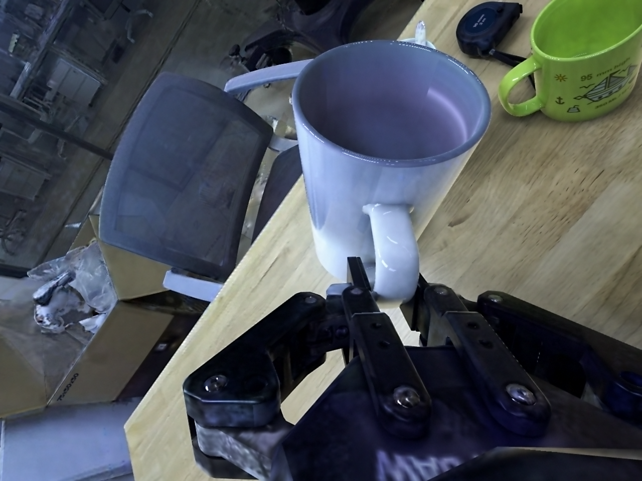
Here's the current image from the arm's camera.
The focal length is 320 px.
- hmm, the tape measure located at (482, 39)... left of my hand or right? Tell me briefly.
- Confirmed: right.
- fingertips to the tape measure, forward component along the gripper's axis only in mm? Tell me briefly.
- It's 303 mm.
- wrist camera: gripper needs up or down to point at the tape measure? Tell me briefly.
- The answer is up.
